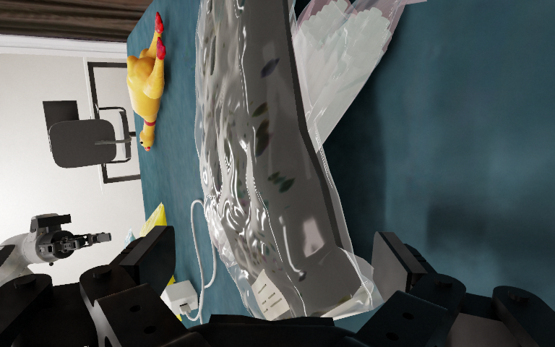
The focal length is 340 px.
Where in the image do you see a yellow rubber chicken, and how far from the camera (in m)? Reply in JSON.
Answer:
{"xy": [151, 80], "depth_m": 0.513}

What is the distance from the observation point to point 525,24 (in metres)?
0.104

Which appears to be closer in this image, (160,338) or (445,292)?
(160,338)

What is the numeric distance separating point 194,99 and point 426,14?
1.095ft

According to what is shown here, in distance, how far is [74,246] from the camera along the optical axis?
80.9 centimetres

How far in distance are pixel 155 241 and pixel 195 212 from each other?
374 millimetres

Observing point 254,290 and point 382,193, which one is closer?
point 382,193

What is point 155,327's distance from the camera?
0.232 feet

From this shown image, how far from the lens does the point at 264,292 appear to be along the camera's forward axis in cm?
19.7

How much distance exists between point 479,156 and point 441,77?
0.109 ft

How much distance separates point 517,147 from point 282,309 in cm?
13.4

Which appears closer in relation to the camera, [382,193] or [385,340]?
[385,340]

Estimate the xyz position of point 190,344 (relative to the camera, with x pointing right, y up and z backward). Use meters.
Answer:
(-0.016, -0.032, -0.063)

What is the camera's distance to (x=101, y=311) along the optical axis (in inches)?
3.01

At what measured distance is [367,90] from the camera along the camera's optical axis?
164 mm

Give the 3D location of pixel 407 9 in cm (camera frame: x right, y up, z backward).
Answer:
(5.3, 6.7, -13.9)

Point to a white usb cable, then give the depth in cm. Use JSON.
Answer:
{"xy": [200, 265], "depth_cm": 49.2}

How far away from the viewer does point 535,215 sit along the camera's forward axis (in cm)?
10.7

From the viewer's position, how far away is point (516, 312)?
0.087m
